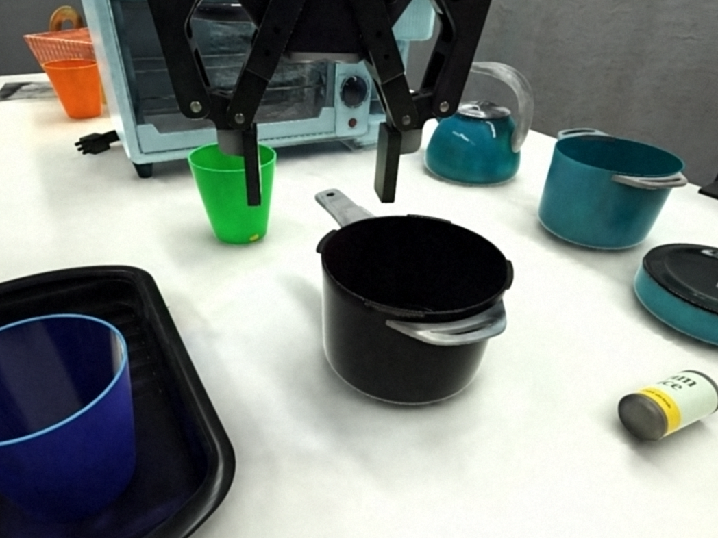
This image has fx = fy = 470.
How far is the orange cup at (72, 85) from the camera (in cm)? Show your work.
Actual size ≈ 10.0 cm
Edge pixels: (69, 59), (76, 118)
Size in pixels = √((76 - 69)² + (118 - 59)²) = 59 px
Depth = focal length · actual size / size in pixels = 470 · 10.0 / 59 = 79.7 cm
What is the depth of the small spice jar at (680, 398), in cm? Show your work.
Actual size ≈ 5.9 cm
Edge pixels: (624, 426), (715, 381)
Size in pixels = √((715 - 624)² + (426 - 381)²) = 102 px
Depth = focal length · actual size / size in pixels = 470 · 5.9 / 102 = 27.2 cm
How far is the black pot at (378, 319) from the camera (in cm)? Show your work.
Actual size ≈ 10.2 cm
Edge pixels: (322, 283), (500, 334)
Size in pixels = √((500 - 322)² + (334 - 283)²) = 185 px
Depth = focal length · actual size / size in pixels = 470 · 10.2 / 185 = 25.9 cm
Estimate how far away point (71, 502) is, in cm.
21.1
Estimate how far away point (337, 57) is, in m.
0.201
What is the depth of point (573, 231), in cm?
45.5
